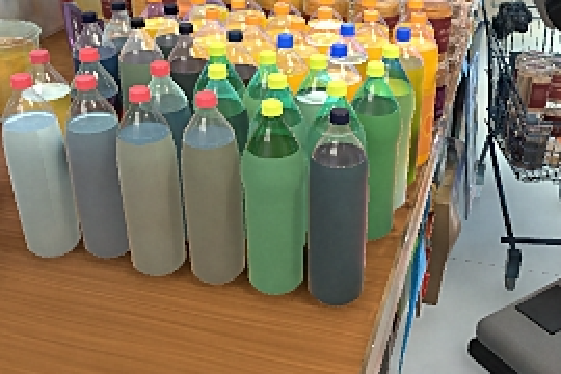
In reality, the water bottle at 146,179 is 9.1cm wide.
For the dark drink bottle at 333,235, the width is 9.0cm.
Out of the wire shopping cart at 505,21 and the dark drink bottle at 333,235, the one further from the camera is the wire shopping cart.
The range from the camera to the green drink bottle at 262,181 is 107.4cm.
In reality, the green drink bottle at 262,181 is 8.9cm wide.
